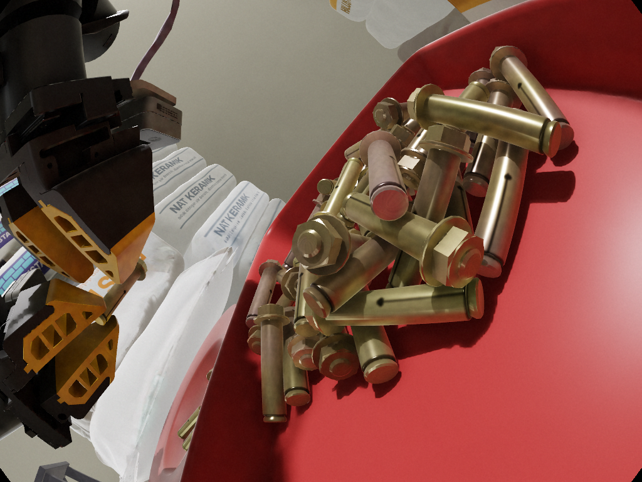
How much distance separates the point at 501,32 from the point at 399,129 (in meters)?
0.076

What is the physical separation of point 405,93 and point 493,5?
0.150 m

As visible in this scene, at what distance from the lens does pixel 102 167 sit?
0.083 m

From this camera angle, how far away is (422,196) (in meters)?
0.080

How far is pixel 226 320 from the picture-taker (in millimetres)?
249

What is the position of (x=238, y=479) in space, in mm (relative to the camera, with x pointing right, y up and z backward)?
(-35, -102, -80)

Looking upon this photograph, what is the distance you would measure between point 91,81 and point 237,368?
0.155 m

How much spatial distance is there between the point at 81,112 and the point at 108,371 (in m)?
0.142

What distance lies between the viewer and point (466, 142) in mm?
73

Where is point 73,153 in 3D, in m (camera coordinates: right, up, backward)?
(-0.103, 0.036, -0.075)

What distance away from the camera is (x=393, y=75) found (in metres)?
0.205

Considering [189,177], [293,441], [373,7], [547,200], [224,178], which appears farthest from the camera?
[224,178]

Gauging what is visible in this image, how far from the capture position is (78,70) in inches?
2.86

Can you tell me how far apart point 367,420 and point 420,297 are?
0.144 ft

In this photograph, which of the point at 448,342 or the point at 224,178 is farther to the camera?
the point at 224,178

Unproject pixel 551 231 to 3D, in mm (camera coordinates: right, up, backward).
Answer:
(63, 2, -55)

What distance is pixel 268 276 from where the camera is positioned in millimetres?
184

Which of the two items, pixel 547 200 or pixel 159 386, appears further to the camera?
pixel 159 386

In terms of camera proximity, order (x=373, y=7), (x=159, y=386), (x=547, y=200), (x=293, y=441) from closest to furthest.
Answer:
(x=547, y=200), (x=293, y=441), (x=159, y=386), (x=373, y=7)

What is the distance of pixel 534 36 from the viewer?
0.208 ft

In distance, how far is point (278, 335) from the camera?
126 mm

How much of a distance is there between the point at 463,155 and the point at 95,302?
19.0cm
